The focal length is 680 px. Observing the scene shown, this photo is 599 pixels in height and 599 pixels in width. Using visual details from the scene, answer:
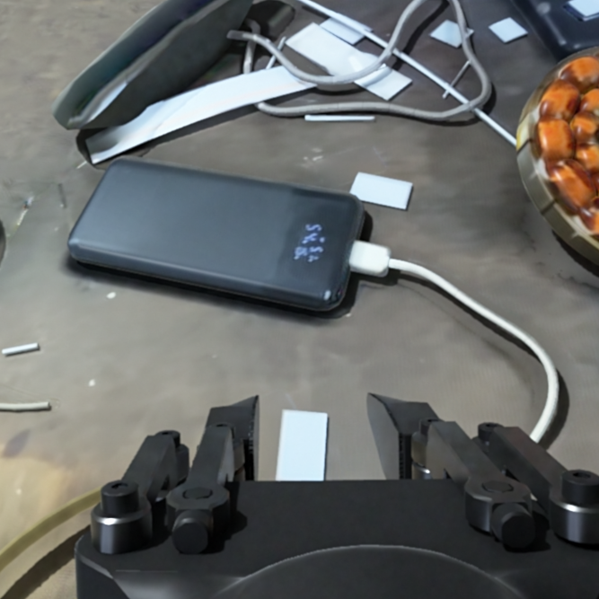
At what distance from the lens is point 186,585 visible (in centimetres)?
10.5

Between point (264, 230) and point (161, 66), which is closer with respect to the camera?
point (264, 230)

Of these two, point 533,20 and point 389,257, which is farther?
point 533,20

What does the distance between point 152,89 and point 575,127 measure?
0.748 feet

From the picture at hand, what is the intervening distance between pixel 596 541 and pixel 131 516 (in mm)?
75

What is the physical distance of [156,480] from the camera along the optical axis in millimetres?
133

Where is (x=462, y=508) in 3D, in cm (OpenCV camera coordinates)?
(2.9, 3.8, 13.0)

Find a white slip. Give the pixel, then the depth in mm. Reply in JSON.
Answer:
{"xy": [299, 456], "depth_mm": 287}

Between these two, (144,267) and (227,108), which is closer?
(144,267)

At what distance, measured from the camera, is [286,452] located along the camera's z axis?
288mm

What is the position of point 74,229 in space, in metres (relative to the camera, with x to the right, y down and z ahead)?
(-0.115, -0.036, 0.342)

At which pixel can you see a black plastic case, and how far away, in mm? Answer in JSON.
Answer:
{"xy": [562, 41], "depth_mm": 403}

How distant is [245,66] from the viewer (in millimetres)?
421

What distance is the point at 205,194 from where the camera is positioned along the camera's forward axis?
1.156ft

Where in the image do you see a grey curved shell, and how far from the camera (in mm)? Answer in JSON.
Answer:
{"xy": [154, 61], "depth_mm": 369}

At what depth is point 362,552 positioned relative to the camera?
0.294 feet

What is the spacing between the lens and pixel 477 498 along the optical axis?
12.0cm

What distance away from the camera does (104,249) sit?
13.17 inches

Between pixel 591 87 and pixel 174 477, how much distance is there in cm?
29.1

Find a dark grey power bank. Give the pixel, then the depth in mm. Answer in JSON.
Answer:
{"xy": [222, 229], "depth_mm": 339}

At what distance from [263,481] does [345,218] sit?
216 mm
